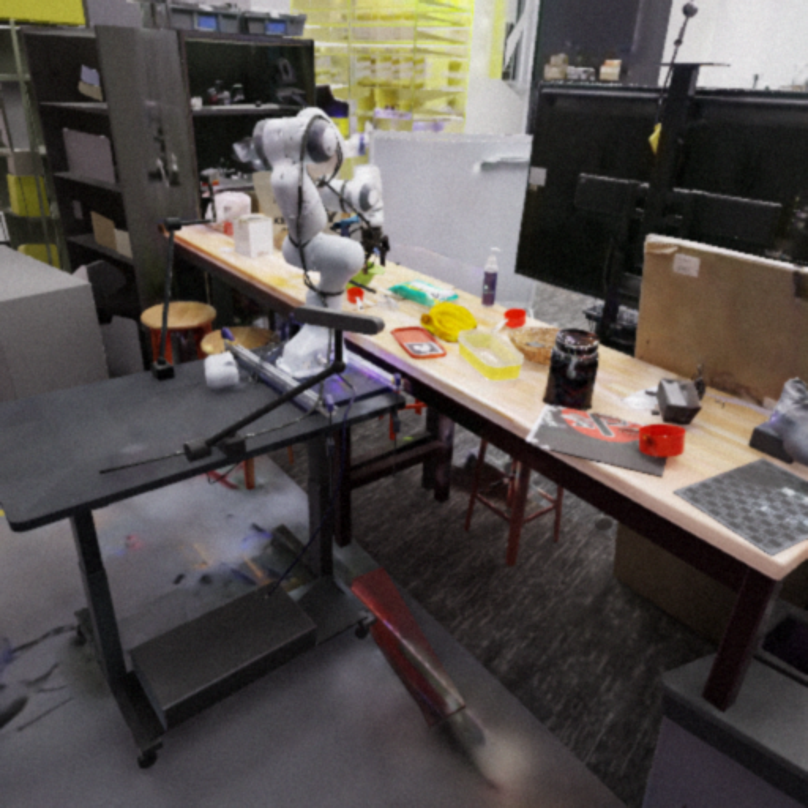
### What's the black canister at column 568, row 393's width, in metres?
0.11m

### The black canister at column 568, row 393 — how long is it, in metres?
0.19m

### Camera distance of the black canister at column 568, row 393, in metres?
1.60m

